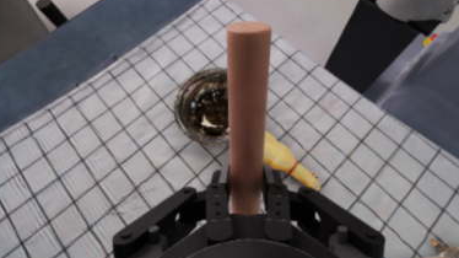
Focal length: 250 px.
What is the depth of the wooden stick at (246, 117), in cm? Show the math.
Actual size ≈ 2.5 cm
Edge pixels: (228, 117), (266, 117)
Size in the image = 266 - 228 = 38 px
Distance from the camera = focal length * actual size / size in the image = 250 * 2.5 / 38 = 16.4 cm
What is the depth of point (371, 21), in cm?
56.8
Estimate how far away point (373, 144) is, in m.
0.41
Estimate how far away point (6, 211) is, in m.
0.37
